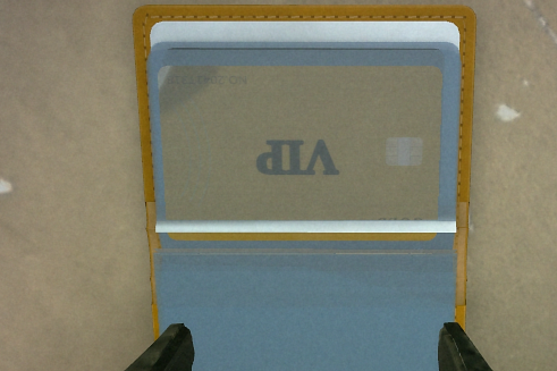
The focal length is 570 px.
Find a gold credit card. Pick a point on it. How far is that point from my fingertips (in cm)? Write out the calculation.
Where the fingertips would meet: at (315, 369), depth ≈ 16.0 cm
Gold credit card: at (336, 237), depth ≈ 18.1 cm
Forward = object depth − fingertip depth = 18.1 − 16.0 = 2.1 cm
Right of the fingertips ≈ 0.5 cm
Down from the fingertips ≈ -3.6 cm
Straight-line distance = √(forward² + right² + down²) = √(2.1² + 0.5² + (-3.6)²) = 4.2 cm
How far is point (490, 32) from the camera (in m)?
0.177
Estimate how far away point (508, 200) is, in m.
0.188
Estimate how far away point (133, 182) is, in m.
0.187
